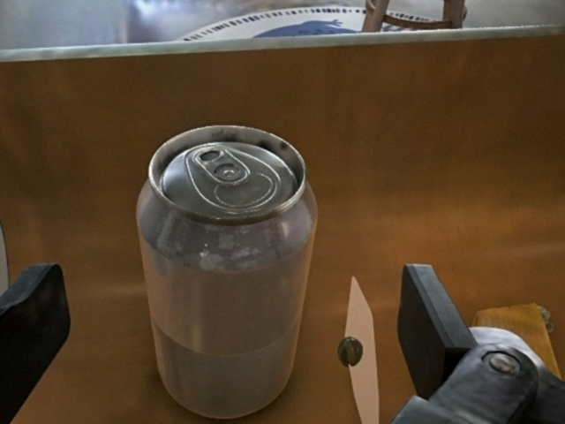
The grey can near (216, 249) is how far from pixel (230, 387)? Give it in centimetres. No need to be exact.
~8 cm
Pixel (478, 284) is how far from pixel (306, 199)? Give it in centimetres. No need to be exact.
~17 cm
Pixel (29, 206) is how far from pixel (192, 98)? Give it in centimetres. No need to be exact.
~10 cm
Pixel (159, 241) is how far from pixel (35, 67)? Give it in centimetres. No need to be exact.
~11 cm
